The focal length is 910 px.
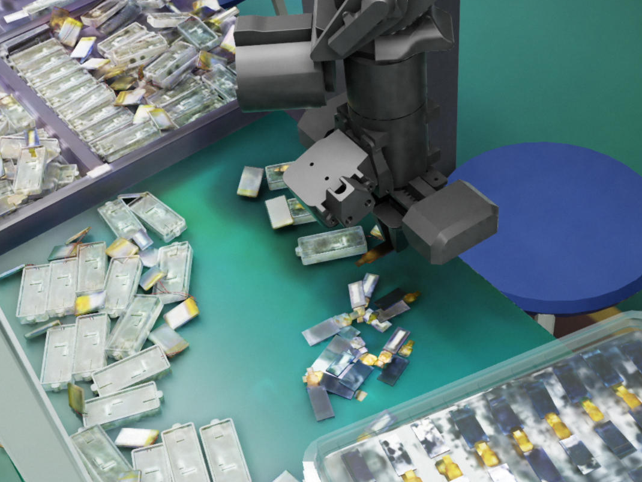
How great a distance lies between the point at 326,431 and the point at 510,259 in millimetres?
511

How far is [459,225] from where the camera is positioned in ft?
2.082

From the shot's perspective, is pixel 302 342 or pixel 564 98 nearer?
pixel 302 342

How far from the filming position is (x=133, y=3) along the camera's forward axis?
42.88 inches

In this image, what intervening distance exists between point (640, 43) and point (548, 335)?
157.3 centimetres

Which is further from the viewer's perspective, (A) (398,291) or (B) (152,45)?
(B) (152,45)

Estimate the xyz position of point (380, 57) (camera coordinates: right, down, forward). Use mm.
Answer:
(39, -120, 599)

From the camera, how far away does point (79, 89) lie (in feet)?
3.232

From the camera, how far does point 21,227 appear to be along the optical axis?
0.839 metres

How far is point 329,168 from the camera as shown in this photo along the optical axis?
65.5cm

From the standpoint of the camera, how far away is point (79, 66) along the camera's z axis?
3.335 feet

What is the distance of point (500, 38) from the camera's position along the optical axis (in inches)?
85.15

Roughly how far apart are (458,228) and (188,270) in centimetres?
26.6

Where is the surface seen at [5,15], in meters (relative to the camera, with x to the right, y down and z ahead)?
(-0.383, -0.273, 1.098)

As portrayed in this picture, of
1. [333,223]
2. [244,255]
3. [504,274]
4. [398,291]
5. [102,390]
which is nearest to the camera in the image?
[333,223]

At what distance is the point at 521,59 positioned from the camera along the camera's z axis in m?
2.097

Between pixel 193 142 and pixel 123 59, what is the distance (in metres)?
0.144
